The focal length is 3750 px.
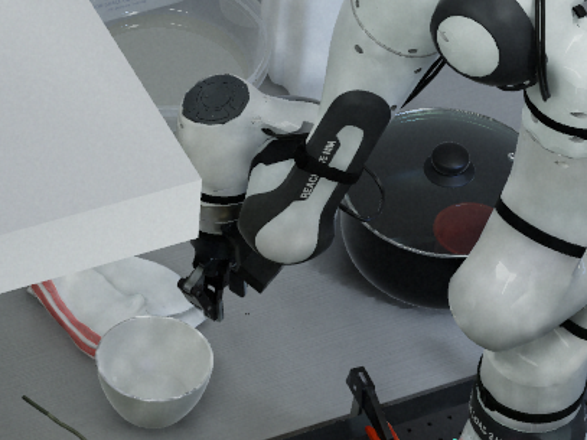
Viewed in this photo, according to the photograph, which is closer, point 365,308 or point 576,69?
point 576,69

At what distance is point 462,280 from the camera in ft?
12.227

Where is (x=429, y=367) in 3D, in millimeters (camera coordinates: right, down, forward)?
(154, 168, 4270)

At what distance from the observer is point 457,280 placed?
146.95 inches

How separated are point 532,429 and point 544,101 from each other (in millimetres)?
437

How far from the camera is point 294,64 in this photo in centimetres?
453.8

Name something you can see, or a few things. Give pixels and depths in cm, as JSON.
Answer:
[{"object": "white bowl", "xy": [170, 367], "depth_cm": 421.5}]

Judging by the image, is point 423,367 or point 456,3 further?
point 423,367

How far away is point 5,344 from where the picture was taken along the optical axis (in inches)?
167.40

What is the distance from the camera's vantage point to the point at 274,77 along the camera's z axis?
4.585 m

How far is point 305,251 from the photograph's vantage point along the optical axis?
3833 millimetres

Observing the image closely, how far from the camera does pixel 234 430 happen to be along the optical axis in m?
4.181

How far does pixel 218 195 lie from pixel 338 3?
60.7 centimetres

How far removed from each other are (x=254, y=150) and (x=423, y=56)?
275 mm

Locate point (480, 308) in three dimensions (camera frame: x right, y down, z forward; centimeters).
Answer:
(18.6, 8.7, 371.1)

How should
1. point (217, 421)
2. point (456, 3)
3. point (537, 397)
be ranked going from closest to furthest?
1. point (456, 3)
2. point (537, 397)
3. point (217, 421)

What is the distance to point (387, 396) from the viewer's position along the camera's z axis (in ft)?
13.889

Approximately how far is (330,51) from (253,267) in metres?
0.312
